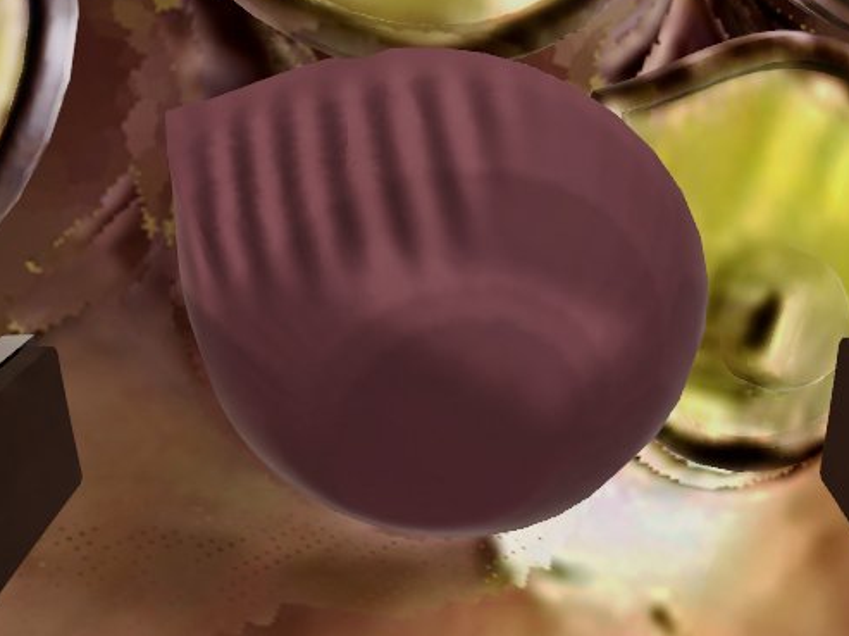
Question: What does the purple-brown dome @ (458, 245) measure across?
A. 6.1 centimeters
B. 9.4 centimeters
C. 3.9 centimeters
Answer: A

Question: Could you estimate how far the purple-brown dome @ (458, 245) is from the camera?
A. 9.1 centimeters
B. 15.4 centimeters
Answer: A

